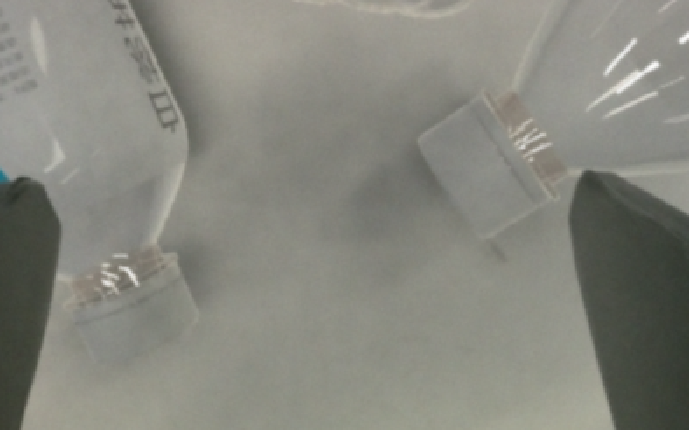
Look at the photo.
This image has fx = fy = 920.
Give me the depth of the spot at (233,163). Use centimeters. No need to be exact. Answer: 26 cm
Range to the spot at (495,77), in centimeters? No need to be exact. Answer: 25 cm
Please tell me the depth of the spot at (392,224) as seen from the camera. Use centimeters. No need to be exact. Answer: 26 cm
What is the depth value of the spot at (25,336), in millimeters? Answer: 139 mm
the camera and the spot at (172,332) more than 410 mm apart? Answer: No
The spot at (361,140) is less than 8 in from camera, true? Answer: No
